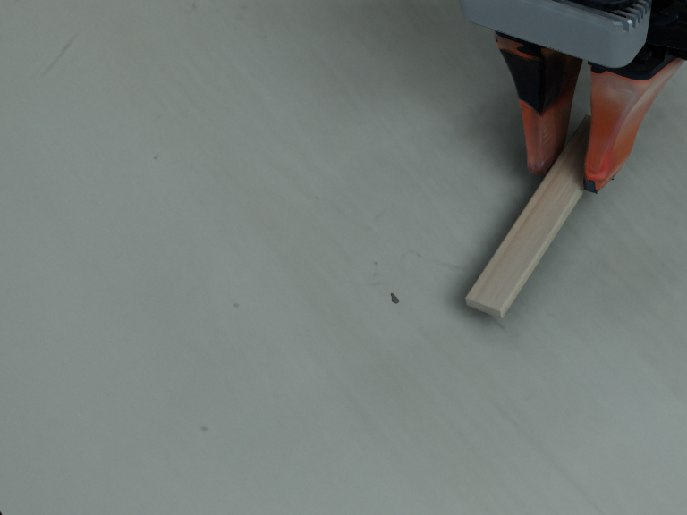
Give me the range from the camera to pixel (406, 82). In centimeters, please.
91.3
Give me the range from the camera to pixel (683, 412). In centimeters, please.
79.2
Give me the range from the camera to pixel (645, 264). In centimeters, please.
83.5
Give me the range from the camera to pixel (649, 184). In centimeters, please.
85.9
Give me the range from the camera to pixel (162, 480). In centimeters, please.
81.2
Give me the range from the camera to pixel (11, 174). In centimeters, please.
91.8
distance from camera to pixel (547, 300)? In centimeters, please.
83.3
